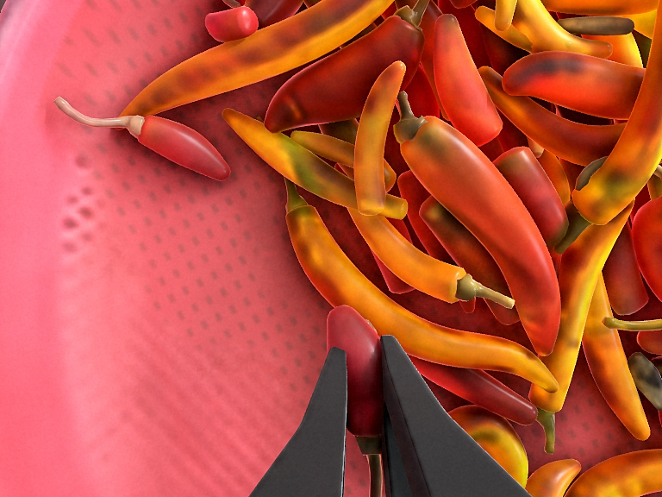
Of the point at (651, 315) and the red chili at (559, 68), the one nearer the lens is the red chili at (559, 68).
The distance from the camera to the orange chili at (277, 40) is 6.6 in.
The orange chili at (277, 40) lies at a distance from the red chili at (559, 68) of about 3.3 in.
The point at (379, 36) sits 6.5 in from the camera.
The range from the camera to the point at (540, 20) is 6.5 in.
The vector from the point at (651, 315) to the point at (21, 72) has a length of 8.5 in.
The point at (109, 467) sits 7.2 in from the camera.
